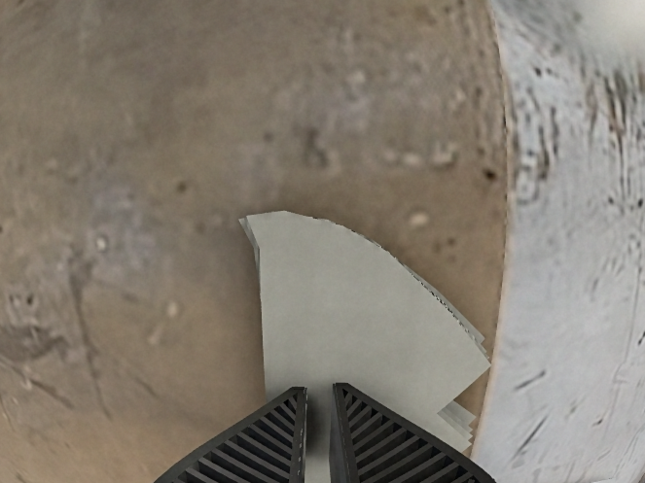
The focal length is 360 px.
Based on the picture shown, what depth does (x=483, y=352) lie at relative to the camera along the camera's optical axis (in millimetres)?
85

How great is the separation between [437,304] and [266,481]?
0.053 meters

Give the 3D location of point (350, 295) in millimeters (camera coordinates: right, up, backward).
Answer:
(6, -12, -79)

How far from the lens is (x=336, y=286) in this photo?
78 mm

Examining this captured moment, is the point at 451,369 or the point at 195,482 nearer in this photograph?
the point at 195,482

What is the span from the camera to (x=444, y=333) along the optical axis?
0.266 feet

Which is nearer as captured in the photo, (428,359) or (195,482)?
(195,482)

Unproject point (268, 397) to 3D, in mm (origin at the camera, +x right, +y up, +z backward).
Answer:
(-13, -39, -82)

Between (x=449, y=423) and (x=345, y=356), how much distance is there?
40mm

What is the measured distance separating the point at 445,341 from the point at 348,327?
2.4 centimetres

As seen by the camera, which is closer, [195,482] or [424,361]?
[195,482]

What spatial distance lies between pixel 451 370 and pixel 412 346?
0.014m

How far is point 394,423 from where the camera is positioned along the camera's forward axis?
6.6cm

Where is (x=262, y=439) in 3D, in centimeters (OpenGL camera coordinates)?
(-1.2, -3.9, -6.3)

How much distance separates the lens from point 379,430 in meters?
0.064

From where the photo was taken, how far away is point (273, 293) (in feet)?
0.256

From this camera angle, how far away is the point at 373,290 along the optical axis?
0.079 metres

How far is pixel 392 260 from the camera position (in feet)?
0.255

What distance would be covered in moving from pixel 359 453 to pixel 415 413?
31 millimetres

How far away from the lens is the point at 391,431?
0.217ft

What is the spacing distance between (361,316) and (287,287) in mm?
18
